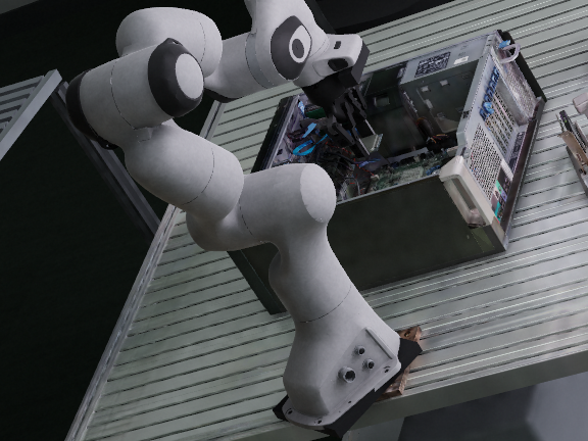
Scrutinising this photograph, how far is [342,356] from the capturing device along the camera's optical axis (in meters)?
4.110

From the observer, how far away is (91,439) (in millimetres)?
4516

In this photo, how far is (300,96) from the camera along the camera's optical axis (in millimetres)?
4728

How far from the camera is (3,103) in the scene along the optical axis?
19.223ft

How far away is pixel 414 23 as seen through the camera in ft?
16.766

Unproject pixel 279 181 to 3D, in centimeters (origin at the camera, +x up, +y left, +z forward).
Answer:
(6.0, 2.2, 398.1)

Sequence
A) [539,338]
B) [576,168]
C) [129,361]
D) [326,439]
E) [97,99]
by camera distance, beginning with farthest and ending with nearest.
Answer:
[326,439], [129,361], [576,168], [539,338], [97,99]

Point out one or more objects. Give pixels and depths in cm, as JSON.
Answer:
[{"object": "gpu", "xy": [583, 162], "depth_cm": 426.2}]

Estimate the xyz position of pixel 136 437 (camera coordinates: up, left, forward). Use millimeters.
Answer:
(-368, 267, 4441)

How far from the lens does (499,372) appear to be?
4044 millimetres

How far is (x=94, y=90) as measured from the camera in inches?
150.28

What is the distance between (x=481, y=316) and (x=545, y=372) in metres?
0.205

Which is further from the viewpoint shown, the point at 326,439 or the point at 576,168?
the point at 326,439

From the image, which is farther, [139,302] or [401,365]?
[139,302]

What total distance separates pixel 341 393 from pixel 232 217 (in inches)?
13.59

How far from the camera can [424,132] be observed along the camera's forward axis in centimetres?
460.4

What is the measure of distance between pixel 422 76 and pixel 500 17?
1.484 ft

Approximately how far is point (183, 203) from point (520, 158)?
804mm
